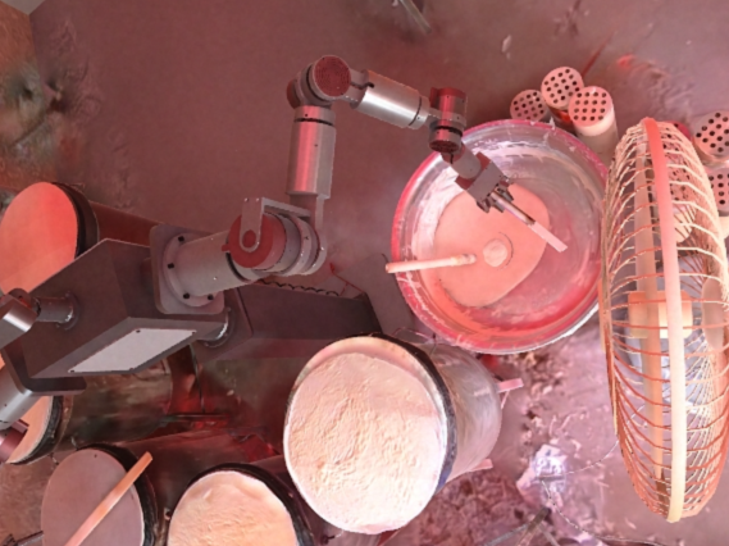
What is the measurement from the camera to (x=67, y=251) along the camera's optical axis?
5.973ft

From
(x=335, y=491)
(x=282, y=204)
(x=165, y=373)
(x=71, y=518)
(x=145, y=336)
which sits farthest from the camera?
(x=165, y=373)

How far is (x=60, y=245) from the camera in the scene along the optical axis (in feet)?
6.014

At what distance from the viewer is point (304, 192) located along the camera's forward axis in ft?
3.607

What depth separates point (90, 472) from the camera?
166.5 centimetres

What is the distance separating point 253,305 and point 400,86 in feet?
2.336

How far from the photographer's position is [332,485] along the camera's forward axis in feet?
4.462

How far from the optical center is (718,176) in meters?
1.436

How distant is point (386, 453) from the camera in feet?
4.304

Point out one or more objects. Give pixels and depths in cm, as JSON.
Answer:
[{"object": "stirring utensil", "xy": [402, 265], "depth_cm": 148.8}]

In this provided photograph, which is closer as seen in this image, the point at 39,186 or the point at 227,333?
the point at 227,333

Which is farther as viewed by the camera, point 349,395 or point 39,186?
point 39,186

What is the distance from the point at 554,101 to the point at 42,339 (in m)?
1.284

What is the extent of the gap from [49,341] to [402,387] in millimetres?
700

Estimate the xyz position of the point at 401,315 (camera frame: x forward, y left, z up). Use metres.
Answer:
(2.167, -0.129, -0.149)

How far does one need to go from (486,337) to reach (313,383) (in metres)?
0.407

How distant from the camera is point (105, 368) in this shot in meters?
1.295

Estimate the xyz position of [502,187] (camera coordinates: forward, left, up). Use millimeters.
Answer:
(1397, -310, 191)
